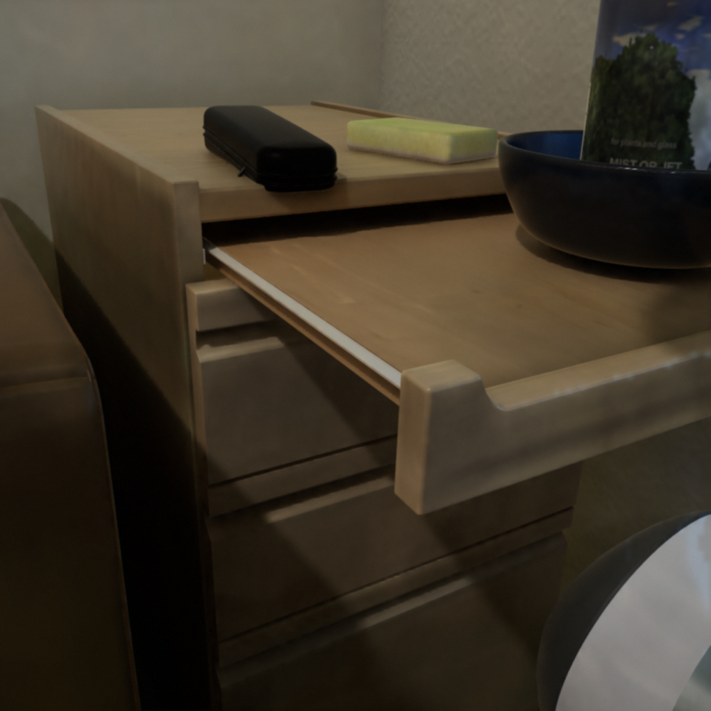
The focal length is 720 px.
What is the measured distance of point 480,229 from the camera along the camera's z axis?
538mm

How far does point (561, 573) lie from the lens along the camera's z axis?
774 millimetres

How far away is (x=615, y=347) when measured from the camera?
333 millimetres

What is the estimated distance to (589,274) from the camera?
439 mm

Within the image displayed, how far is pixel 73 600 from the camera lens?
322mm

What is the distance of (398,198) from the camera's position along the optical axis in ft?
1.71

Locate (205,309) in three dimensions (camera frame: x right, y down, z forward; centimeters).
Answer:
(-9.4, -2.9, 45.4)

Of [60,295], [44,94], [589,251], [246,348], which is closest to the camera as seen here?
[589,251]

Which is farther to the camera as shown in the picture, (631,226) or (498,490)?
(498,490)

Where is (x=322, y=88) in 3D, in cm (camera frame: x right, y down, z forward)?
(-4.9, -39.5, 106.8)

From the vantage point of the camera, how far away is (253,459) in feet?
1.69

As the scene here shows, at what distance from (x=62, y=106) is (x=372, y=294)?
2.276 ft

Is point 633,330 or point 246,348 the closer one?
point 633,330

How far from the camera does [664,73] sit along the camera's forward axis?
1.303ft

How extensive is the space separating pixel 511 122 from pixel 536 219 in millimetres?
490

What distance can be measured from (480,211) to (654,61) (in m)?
0.21

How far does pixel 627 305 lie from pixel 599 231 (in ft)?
0.15

